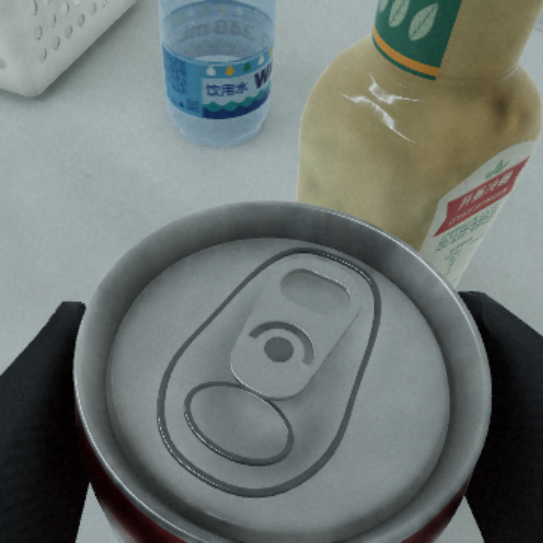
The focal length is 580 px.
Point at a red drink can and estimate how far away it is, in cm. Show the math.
Location: (353, 389)
Opposite edges: (74, 371), (490, 371)
Size in pixels = 490 - 74 = 416 px
Real size ≈ 5.3 cm
Depth = focal length * real size / size in pixels = 580 * 5.3 / 416 = 7.4 cm
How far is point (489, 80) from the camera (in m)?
0.154
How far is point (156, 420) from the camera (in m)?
0.073
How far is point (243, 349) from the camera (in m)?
0.077
